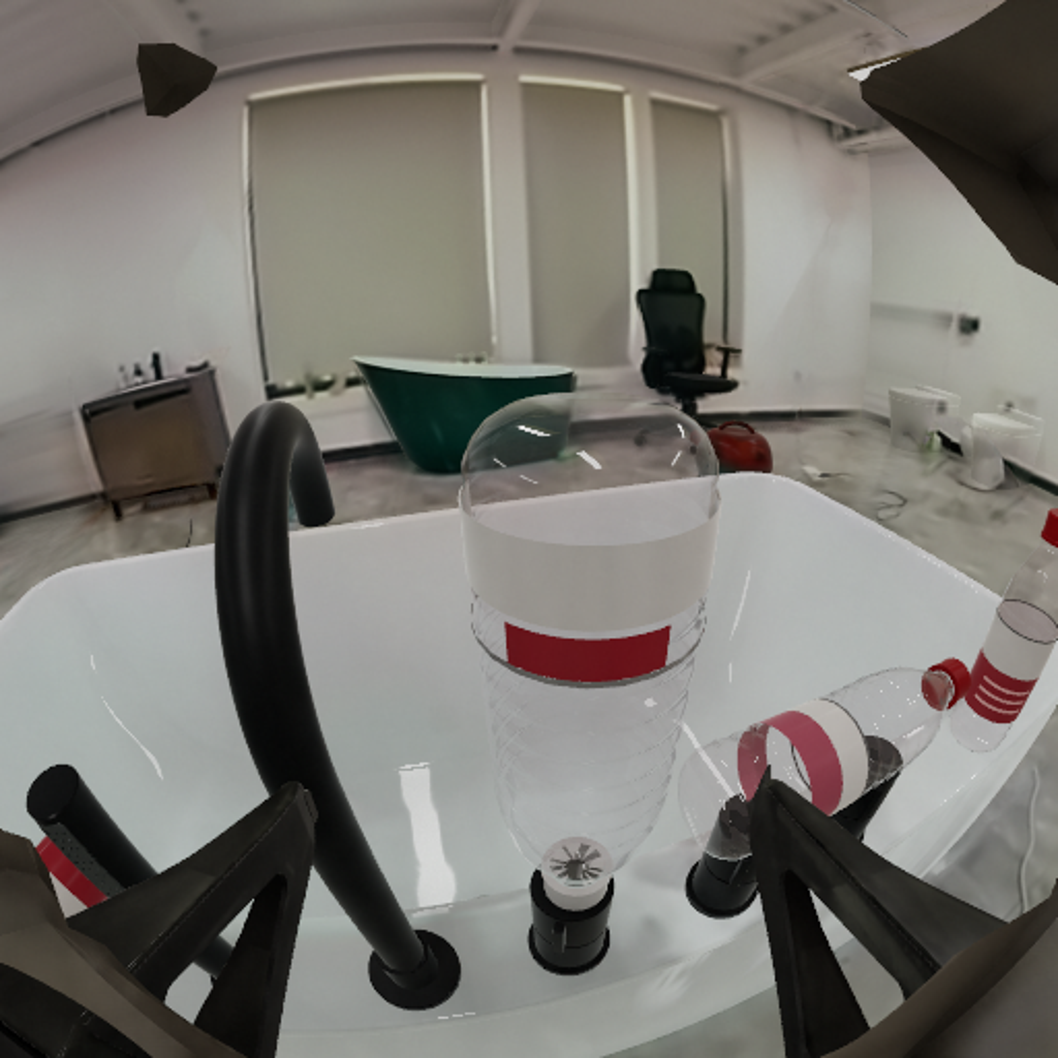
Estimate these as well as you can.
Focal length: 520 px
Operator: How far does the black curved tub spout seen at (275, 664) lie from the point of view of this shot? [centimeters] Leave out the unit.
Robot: 12.6
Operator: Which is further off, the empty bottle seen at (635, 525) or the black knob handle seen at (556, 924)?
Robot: black knob handle
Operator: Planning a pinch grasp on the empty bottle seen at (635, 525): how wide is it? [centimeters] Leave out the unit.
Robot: 5.4
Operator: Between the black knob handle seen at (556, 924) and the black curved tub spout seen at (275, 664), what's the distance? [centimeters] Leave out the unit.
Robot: 18.1
